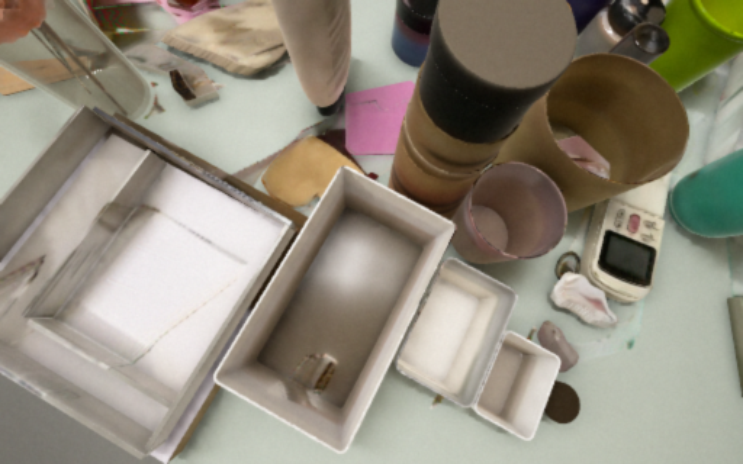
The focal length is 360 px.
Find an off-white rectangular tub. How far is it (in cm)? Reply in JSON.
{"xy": [299, 329], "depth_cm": 31.2}
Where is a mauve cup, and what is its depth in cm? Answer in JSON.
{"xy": [531, 226], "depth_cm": 30.6}
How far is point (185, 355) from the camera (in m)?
0.278
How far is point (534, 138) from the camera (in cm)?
27.7
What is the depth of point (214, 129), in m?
0.351
